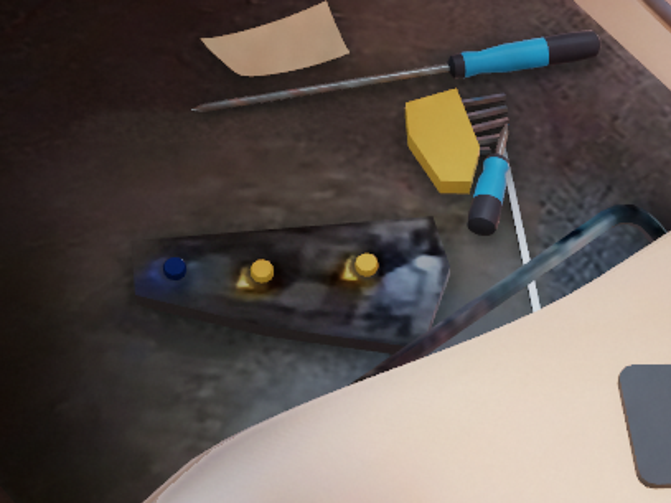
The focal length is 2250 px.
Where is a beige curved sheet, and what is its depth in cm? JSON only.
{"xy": [286, 38], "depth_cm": 155.0}
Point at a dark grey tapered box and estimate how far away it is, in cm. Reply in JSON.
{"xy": [370, 281], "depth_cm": 143.9}
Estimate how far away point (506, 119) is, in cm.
153.1
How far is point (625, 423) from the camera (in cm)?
112.6
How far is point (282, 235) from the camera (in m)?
1.450
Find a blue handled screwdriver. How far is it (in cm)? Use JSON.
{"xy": [469, 66], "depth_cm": 153.9}
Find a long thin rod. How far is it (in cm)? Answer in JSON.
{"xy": [515, 208], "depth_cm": 149.5}
